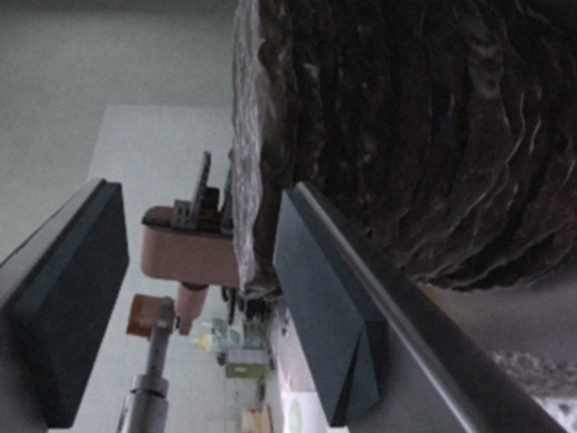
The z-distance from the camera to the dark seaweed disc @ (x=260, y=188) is 131 mm.
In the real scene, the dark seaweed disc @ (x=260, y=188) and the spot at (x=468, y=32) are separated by 110 mm, point to point.
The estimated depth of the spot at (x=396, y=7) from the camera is 162 mm.
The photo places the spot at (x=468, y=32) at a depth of 166 mm.
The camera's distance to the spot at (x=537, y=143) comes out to 194 mm.
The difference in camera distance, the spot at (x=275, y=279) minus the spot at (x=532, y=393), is -105 mm.
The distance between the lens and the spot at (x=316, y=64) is 140 mm.
